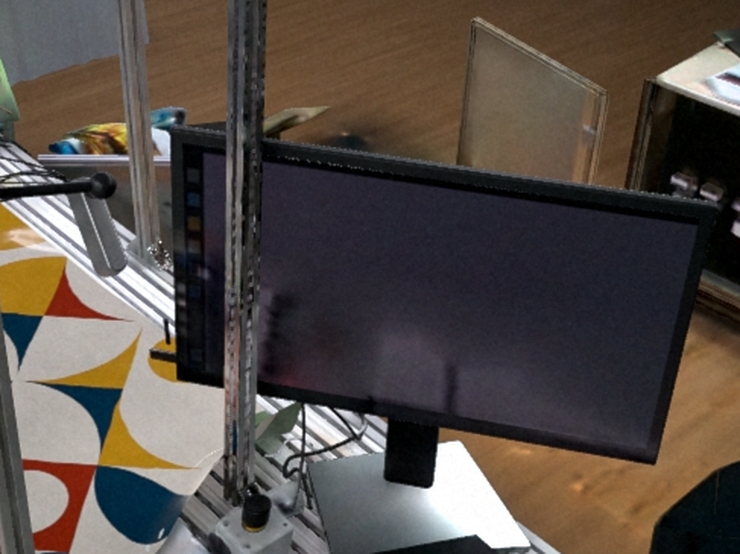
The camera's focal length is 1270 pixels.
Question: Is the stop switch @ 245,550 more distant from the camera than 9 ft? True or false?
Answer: false

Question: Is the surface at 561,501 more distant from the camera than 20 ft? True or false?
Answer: false

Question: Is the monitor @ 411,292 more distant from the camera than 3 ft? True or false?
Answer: true

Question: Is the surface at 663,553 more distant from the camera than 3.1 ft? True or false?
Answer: true

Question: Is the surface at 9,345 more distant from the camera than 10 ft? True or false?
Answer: false

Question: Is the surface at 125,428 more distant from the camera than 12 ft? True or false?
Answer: false

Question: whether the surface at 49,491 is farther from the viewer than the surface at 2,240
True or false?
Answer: false

